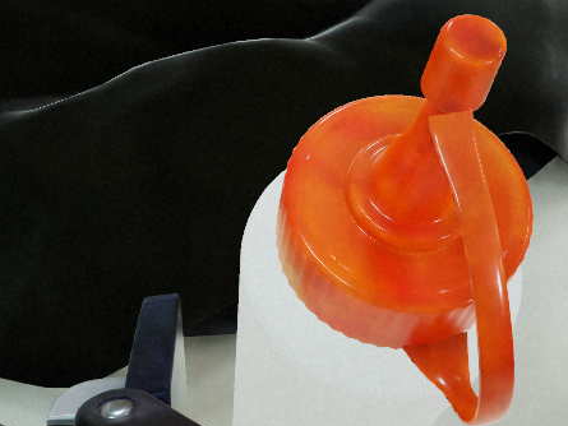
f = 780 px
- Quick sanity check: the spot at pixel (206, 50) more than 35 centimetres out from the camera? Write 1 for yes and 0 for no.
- 0
